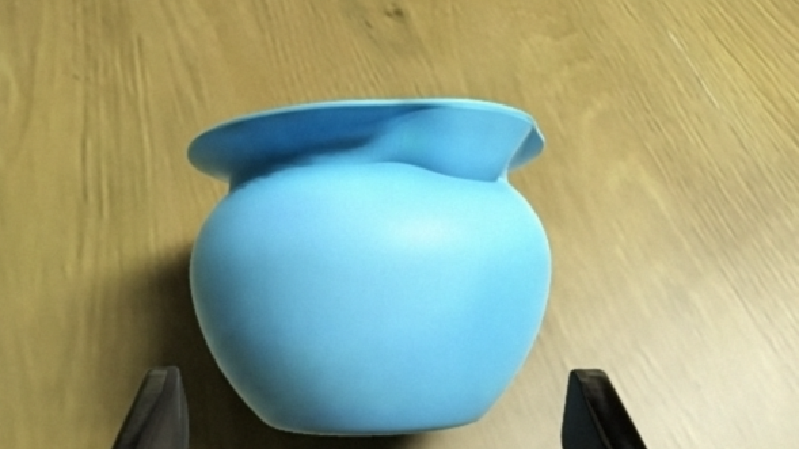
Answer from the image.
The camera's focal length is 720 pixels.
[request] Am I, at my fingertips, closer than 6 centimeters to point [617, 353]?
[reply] No
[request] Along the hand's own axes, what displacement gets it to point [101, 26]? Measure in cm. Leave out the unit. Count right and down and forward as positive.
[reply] -11.6, -5.5, 17.8
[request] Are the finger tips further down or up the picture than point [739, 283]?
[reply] Down
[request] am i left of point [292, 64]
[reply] No
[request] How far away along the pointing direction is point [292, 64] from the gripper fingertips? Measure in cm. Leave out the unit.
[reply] 16.3
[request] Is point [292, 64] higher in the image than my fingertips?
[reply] Yes
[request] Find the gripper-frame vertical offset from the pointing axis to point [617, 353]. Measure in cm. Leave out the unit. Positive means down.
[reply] 3.8
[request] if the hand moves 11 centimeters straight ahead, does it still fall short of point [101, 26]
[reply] Yes
